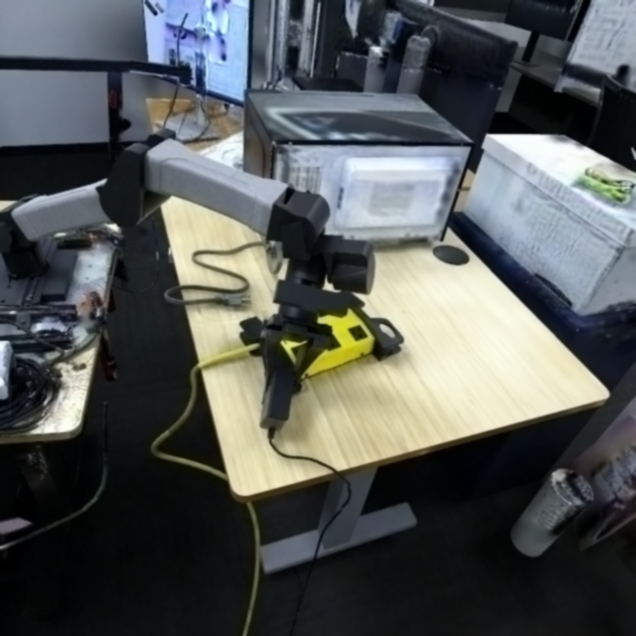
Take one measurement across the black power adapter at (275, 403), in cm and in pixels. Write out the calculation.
Physical size ~ 10.0 cm
Opposite edges: (271, 438), (281, 366)
Size in pixels = sqrt((281 - 271)**2 + (438 - 366)**2) = 73 px
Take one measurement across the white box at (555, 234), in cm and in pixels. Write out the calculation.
Physical size ~ 19.5 cm
Opposite edges: (531, 274), (571, 210)
Size in pixels = sqrt((571 - 531)**2 + (274 - 210)**2) = 75 px
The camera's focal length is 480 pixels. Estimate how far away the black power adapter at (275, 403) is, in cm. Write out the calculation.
Distance = focal length * physical size / size in pixels = 480 * 10.0 / 73 = 65.8 cm
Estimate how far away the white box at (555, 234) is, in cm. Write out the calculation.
Distance = focal length * physical size / size in pixels = 480 * 19.5 / 75 = 124.8 cm
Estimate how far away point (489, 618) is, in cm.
134.6
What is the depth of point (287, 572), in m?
1.37
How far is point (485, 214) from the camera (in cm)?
140.1
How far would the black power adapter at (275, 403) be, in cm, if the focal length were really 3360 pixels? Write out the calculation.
Distance = focal length * physical size / size in pixels = 3360 * 10.0 / 73 = 460.3 cm
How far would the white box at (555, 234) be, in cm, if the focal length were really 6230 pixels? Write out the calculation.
Distance = focal length * physical size / size in pixels = 6230 * 19.5 / 75 = 1619.8 cm
